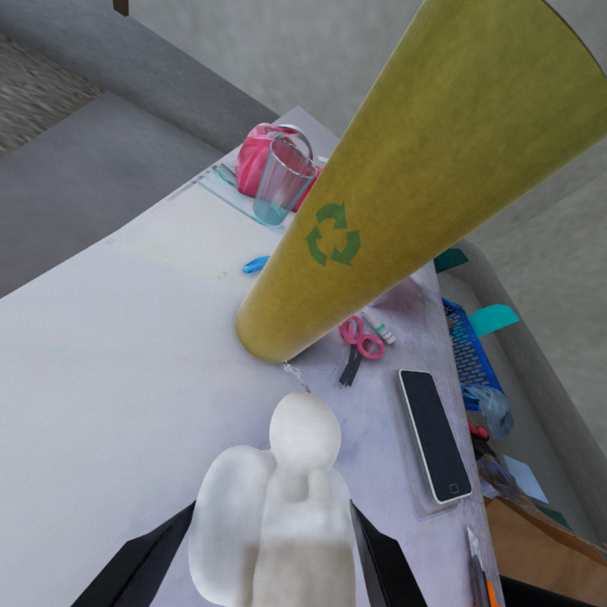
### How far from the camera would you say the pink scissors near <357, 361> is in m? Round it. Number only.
0.32

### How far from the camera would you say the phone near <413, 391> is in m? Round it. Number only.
0.34

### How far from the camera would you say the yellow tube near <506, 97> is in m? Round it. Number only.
0.07

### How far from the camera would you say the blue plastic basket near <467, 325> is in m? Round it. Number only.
0.88

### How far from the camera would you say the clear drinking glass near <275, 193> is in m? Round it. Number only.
0.33

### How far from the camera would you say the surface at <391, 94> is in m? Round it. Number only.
0.09

